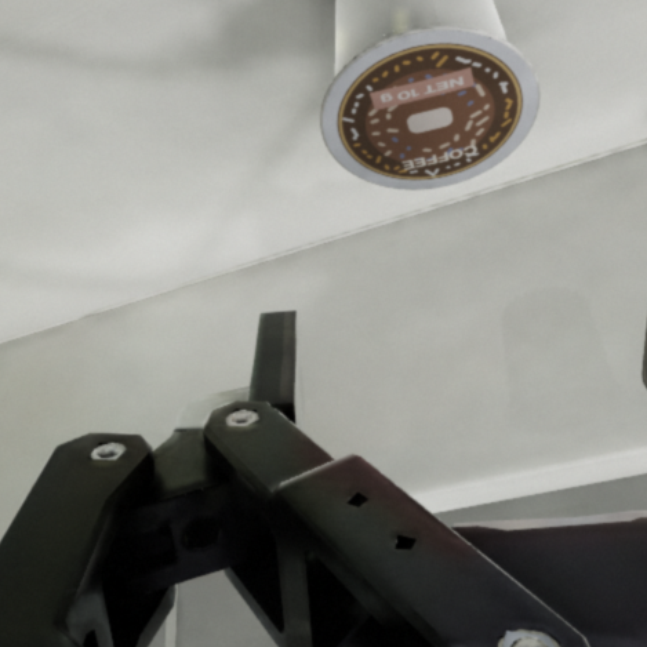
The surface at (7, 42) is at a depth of 21.7 cm.
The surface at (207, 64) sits 22.6 cm from the camera.
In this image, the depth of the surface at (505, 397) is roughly 24.1 cm.
